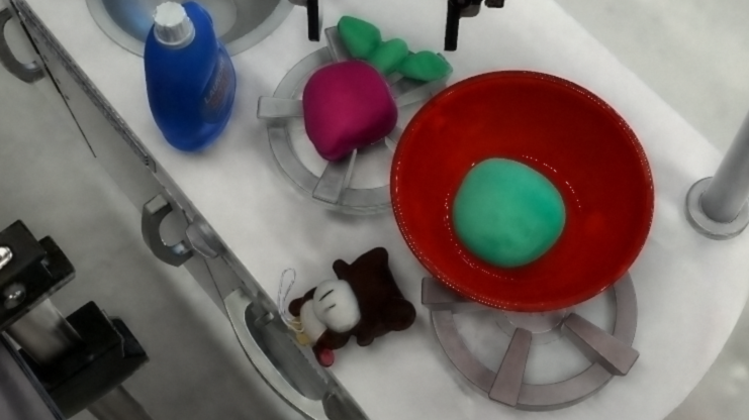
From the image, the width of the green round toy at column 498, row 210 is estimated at 2.7 inches.
